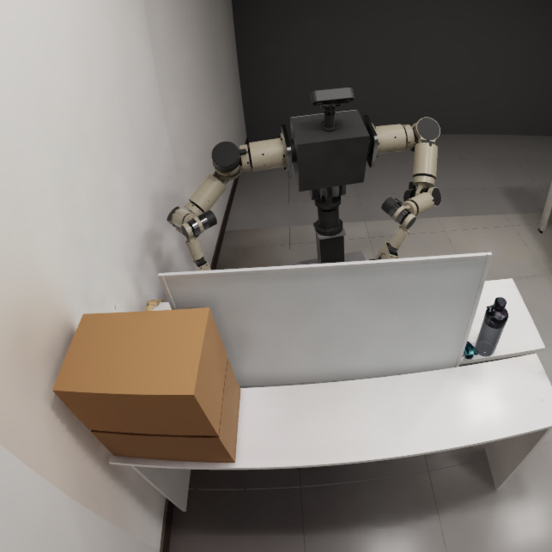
Query: Is the brown cardboard box at (145, 446) set back farther from the camera than the point at (287, 249)?
[A] No
[B] Yes
Result: [A] No
Query: Is the point at (214, 500) set back farther from the camera than the point at (532, 409)?
[A] No
[B] Yes
Result: [B] Yes
Query: Given 90 in, is the point at (74, 422) nearer the camera than that?
[A] Yes
[B] No
Result: [A] Yes
Query: What's the distance to the point at (98, 477) from the camera position?
[A] 46.9 in
[B] 28.8 in
[C] 17.7 in
Result: [A] 46.9 in
Query: What is the distance between the camera and the point at (364, 315)?
[A] 45.8 in
[B] 73.6 in
Result: [A] 45.8 in
Query: Distance of the point at (70, 41) from the lens?
[A] 88.5 in
[B] 42.6 in
Result: [B] 42.6 in
